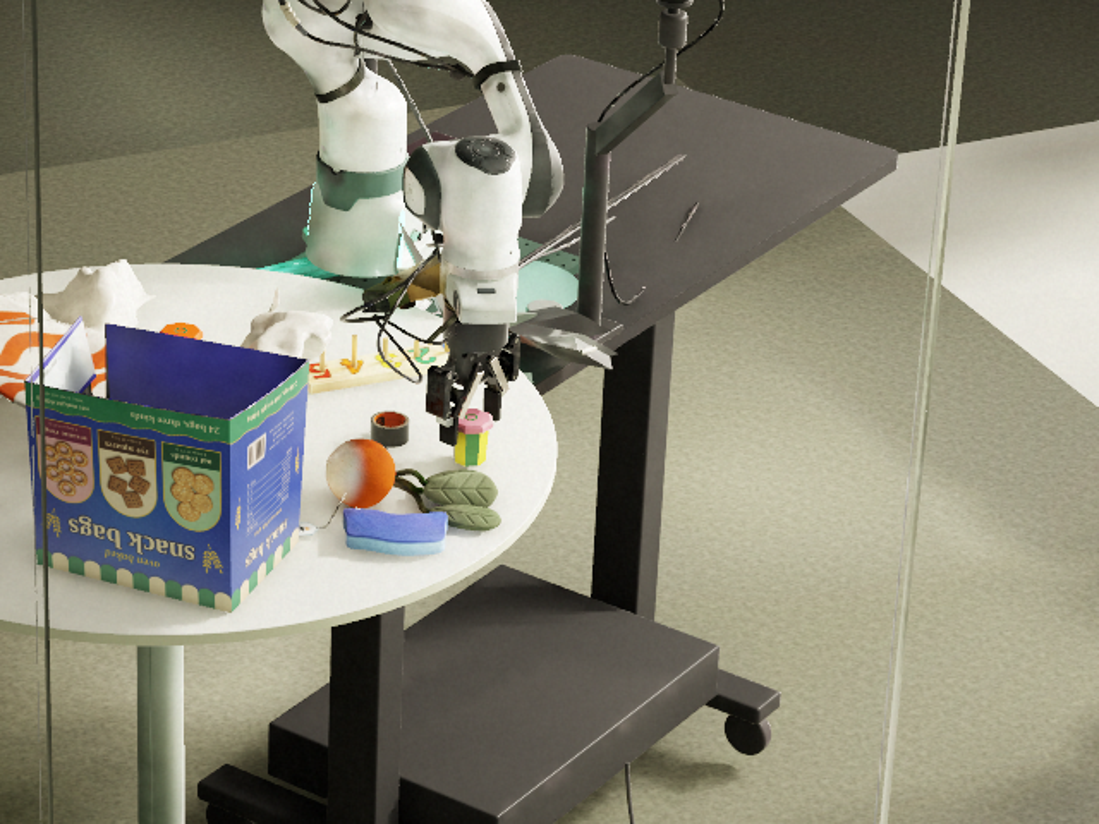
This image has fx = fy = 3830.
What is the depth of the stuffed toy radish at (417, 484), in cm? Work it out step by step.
Actual size ≈ 18.9 cm
Edge pixels: (330, 486), (494, 483)
Size in pixels = √((494 − 330)² + (486 − 483)²) = 164 px
Distance from the camera = focal length × actual size ÷ size in pixels = 3830 × 18.9 ÷ 164 = 441.4 cm
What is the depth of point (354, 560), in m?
4.22
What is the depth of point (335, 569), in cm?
419.8
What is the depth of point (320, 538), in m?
4.26
